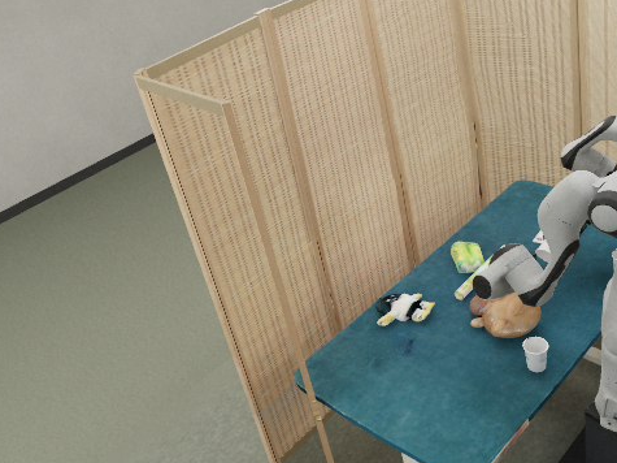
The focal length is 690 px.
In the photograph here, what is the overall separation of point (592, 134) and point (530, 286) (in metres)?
0.582

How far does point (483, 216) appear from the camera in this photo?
2.802m

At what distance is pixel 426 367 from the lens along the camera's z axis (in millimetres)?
2192

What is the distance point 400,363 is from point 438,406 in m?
0.217

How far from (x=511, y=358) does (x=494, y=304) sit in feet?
0.604

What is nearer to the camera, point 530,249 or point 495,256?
point 495,256

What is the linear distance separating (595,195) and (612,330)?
34.1cm

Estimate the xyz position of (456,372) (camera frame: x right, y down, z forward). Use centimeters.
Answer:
(45.9, 43.5, 214.7)

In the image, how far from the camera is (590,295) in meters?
2.294

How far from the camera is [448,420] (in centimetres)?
200.4

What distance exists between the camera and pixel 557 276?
177.5 centimetres

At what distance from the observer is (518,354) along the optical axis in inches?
84.70

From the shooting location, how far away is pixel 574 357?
209.3 cm

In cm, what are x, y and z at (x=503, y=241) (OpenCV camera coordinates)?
(75.0, 3.8, 264.0)

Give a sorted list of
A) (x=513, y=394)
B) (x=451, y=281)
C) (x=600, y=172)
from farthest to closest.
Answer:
(x=451, y=281), (x=600, y=172), (x=513, y=394)

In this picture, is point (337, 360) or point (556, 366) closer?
point (556, 366)

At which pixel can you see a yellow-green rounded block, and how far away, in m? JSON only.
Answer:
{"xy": [468, 256], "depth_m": 2.523}

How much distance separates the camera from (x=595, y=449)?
78.04 inches
